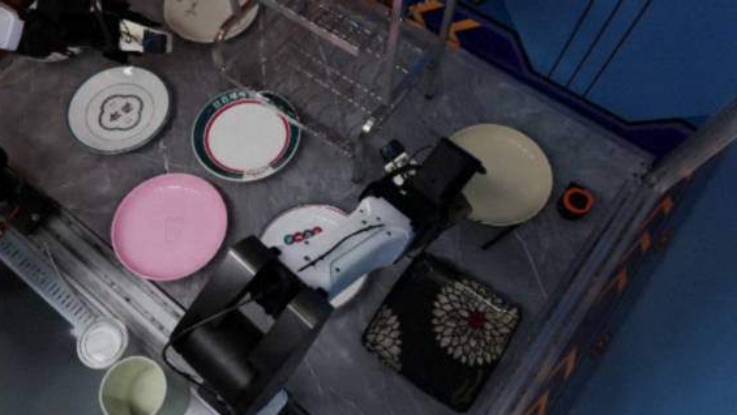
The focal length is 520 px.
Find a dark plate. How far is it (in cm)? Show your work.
Pixel: (468, 332)
Edge pixels: (386, 295), (496, 366)
Apparent span = sqrt((496 - 386)^2 + (366 - 295)^2) = 131 px
Physical span: about 19.5 cm
Depth = focal length * physical span / apparent span = 520 * 19.5 / 131 = 77.4 cm
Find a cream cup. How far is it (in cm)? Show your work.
Pixel: (128, 399)
Edge pixels: (100, 387), (190, 398)
Apparent span = sqrt((190 - 100)^2 + (398 - 387)^2) = 91 px
Physical span: about 13.8 cm
Depth = focal length * physical span / apparent span = 520 * 13.8 / 91 = 78.9 cm
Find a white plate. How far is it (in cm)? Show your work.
Pixel: (129, 118)
Edge pixels: (66, 109), (170, 109)
Apparent span = 170 - 66 = 104 px
Physical span: about 20.0 cm
Depth = focal length * physical span / apparent span = 520 * 20.0 / 104 = 100.0 cm
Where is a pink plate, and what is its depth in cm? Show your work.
Pixel: (166, 230)
Edge pixels: (112, 227), (226, 227)
Apparent span = 226 - 112 = 114 px
Physical span: about 19.6 cm
Depth = focal length * physical span / apparent span = 520 * 19.6 / 114 = 89.4 cm
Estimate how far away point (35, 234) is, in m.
0.921
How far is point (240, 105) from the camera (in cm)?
99.0
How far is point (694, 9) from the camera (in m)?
0.728
